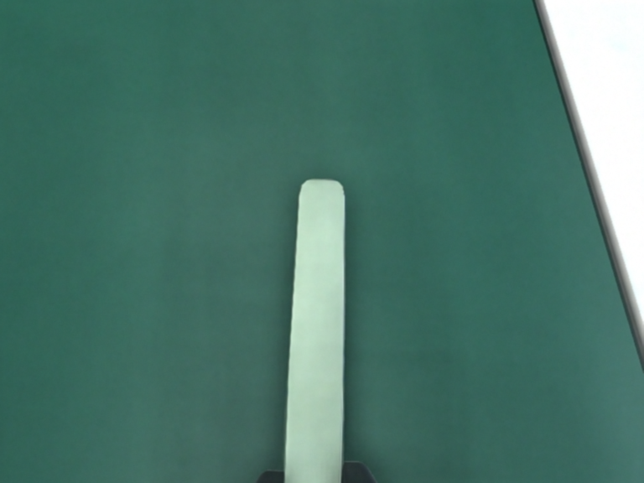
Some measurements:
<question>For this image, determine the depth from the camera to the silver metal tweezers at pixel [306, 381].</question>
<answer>About 11.9 centimetres.</answer>
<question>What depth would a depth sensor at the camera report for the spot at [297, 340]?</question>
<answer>About 12.3 centimetres.</answer>
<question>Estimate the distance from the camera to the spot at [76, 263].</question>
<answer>About 13.4 centimetres.</answer>
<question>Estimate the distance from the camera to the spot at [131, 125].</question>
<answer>About 14.8 centimetres.</answer>
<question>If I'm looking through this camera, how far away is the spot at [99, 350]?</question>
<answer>About 12.6 centimetres.</answer>
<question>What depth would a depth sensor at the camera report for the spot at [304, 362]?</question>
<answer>About 12.1 centimetres.</answer>
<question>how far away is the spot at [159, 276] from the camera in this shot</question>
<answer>About 13.3 centimetres.</answer>
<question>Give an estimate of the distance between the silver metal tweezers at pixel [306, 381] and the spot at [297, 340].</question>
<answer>About 0.7 centimetres.</answer>
